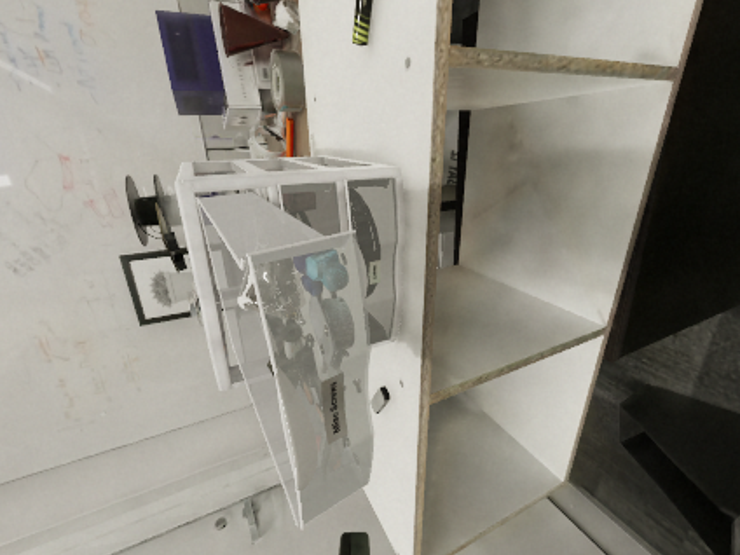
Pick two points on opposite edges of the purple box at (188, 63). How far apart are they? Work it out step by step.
Actual span: about 10.5 cm
Edges: (167, 67), (217, 58)
Apparent span = sqrt((217 - 167)^2 + (67 - 58)^2) = 51 px
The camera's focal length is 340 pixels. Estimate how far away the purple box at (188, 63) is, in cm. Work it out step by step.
Distance from the camera = focal length * actual span / apparent span = 340 * 10.5 / 51 = 70.0 cm
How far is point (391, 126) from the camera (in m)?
0.29
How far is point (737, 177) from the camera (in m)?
0.48
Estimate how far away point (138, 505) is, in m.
1.11
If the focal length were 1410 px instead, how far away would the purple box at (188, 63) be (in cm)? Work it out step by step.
Distance from the camera = focal length * actual span / apparent span = 1410 * 10.5 / 51 = 290.3 cm
